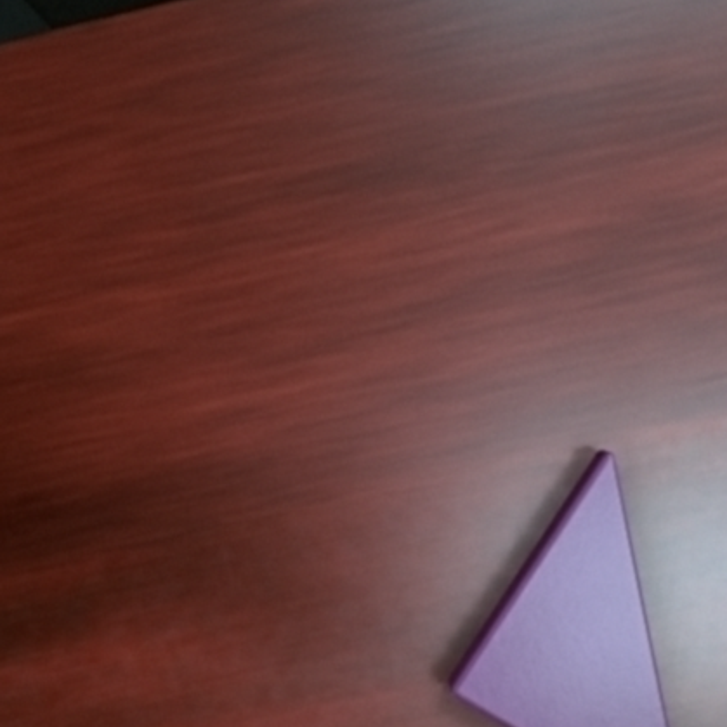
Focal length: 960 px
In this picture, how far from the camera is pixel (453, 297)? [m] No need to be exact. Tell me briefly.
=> Somewhere near 0.23 m.
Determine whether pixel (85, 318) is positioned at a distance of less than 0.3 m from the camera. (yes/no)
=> yes
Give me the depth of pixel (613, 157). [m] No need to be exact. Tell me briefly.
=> I'd say 0.23 m.
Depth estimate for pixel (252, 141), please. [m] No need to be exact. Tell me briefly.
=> Approximately 0.23 m.
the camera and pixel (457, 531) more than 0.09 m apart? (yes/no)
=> yes
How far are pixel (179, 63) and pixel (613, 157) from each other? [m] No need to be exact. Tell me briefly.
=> Just about 0.10 m.
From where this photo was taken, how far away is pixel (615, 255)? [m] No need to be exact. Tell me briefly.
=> I'd say 0.23 m.
